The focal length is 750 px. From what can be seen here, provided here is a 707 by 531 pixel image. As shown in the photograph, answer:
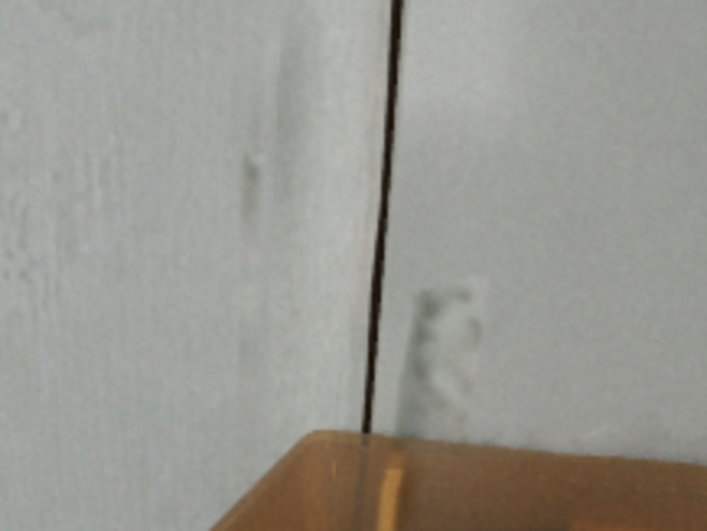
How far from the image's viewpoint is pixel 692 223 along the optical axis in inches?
5.10

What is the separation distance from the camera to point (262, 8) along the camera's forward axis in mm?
153

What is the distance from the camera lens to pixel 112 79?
0.166 meters

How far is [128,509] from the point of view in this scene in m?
0.193

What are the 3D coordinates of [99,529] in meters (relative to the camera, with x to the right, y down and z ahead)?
(-0.074, 0.075, 0.198)

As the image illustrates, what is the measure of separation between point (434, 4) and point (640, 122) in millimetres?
43

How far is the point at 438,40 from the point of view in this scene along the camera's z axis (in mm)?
135

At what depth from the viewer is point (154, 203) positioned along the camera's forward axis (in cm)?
17.0

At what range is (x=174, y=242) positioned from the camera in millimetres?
171

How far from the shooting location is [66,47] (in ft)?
0.547

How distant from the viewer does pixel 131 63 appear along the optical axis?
16.4 centimetres

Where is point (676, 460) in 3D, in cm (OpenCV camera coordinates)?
(6.6, 3.8, 13.9)

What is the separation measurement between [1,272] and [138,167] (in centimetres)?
5.3

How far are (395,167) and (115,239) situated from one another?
0.241 feet

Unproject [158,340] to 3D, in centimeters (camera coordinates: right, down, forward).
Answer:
(-4.8, 1.8, 17.8)
